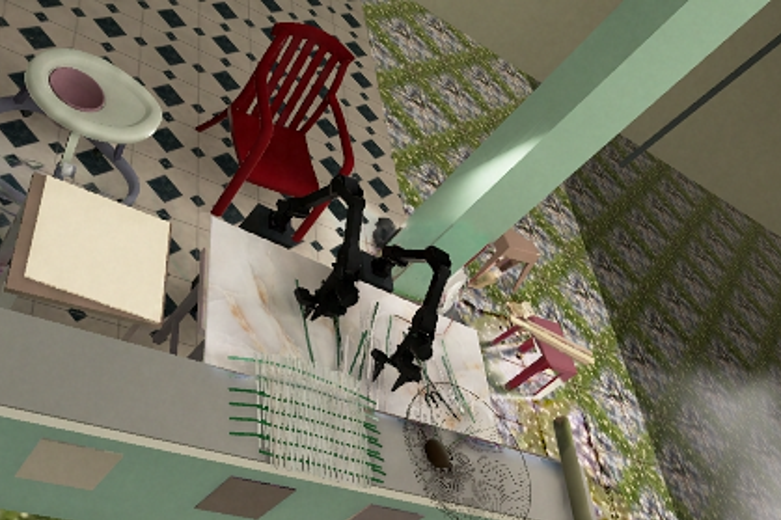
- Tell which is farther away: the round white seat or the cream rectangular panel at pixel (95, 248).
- the round white seat
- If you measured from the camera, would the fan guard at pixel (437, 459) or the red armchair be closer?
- the fan guard
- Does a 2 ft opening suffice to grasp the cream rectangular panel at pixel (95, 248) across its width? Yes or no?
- yes
